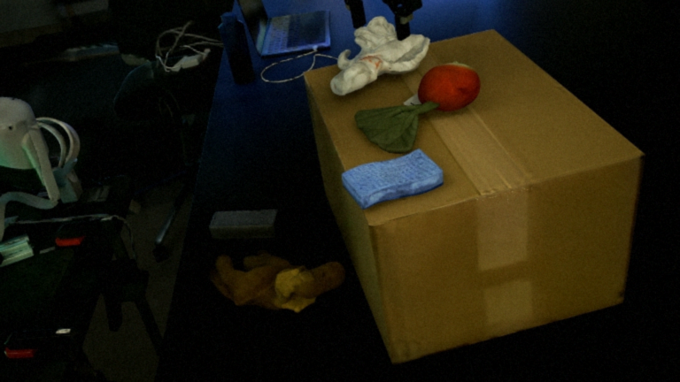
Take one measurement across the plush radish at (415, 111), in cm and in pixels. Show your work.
True size ≈ 18.1 cm
Edge pixels: (368, 139), (478, 76)
Size in pixels = √((478 - 368)² + (139 - 76)²) = 127 px
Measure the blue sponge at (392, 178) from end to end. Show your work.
True size ≈ 11.7 cm
Edge pixels: (348, 191), (438, 166)
Size in pixels = √((438 - 348)² + (191 - 166)²) = 93 px
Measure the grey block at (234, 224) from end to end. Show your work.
True size ≈ 13.1 cm
Edge pixels: (209, 226), (279, 223)
Size in pixels = √((279 - 209)² + (226 - 223)²) = 70 px
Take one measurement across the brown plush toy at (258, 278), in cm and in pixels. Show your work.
True size ≈ 22.0 cm
Edge pixels: (209, 272), (335, 288)
Size in pixels = √((335 - 209)² + (288 - 272)²) = 127 px
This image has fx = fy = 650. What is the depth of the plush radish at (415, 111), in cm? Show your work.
Depth = focal length · true size / size in pixels = 650 · 18.1 / 127 = 92.6 cm
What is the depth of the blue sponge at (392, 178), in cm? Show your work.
Depth = focal length · true size / size in pixels = 650 · 11.7 / 93 = 81.8 cm
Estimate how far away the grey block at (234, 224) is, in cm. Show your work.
Depth = focal length · true size / size in pixels = 650 · 13.1 / 70 = 121.6 cm
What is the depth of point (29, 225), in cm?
105.8
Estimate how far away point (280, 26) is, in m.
2.062
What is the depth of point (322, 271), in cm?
104.2
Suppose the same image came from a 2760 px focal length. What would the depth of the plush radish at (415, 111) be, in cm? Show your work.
Depth = focal length · true size / size in pixels = 2760 · 18.1 / 127 = 393.4 cm
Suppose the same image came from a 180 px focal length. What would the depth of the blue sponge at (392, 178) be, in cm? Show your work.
Depth = focal length · true size / size in pixels = 180 · 11.7 / 93 = 22.6 cm
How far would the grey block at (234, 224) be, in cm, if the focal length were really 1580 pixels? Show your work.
Depth = focal length · true size / size in pixels = 1580 · 13.1 / 70 = 295.7 cm
